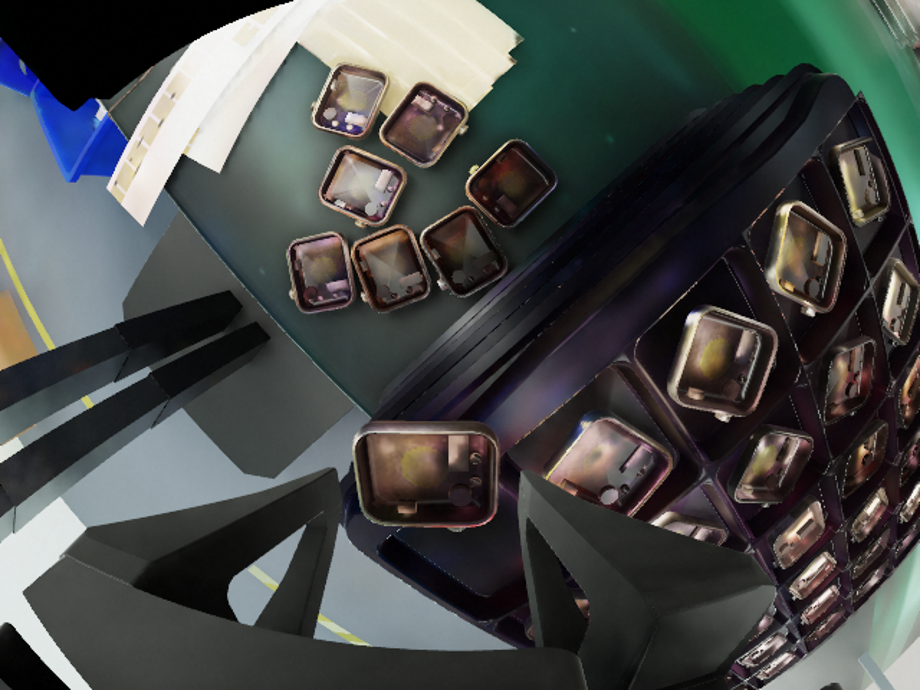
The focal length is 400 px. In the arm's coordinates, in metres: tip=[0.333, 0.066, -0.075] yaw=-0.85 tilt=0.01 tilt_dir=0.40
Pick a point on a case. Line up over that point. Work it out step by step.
Case: at (462, 467)
Where the gripper would land: (431, 460)
Offset right in the image ≈ 0.011 m
Offset up in the image ≈ 0.000 m
Image right, in the arm's axes = (cos(yaw), sin(yaw)) = (cos(-0.85), sin(-0.85)) = (0.660, -0.751)
Image up, in the arm's axes = (-sin(yaw), cos(yaw)) = (0.751, 0.660)
Move = offset right × image right + offset up × image up = 0.011 × (0.660, -0.751) + 0.000 × (0.751, 0.660) = (0.007, -0.008) m
New position = tip + move = (0.333, 0.066) + (0.007, -0.008) = (0.340, 0.058) m
Distance to move = √(0.007² + (-0.008)²) = 0.011 m
Already lined up (within 0.02 m)? 0.011 < 0.02, so yes
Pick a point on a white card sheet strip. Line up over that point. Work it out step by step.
White card sheet strip: at (160, 137)
Where the gripper would land: (431, 460)
Offset right in the image ≈ -0.196 m
Offset up in the image ≈ 0.156 m
Image right, in the arm's axes = (cos(yaw), sin(yaw)) = (cos(-0.85), sin(-0.85)) = (0.660, -0.751)
Image up, in the arm's axes = (-sin(yaw), cos(yaw)) = (0.751, 0.660)
Move = offset right × image right + offset up × image up = -0.196 × (0.660, -0.751) + 0.156 × (0.751, 0.660) = (-0.012, 0.250) m
New position = tip + move = (0.333, 0.066) + (-0.012, 0.250) = (0.321, 0.316) m
Distance to move = √((-0.012)² + 0.250²) = 0.250 m
Already lined up (within 0.02 m)? 0.250 ≥ 0.02, so no
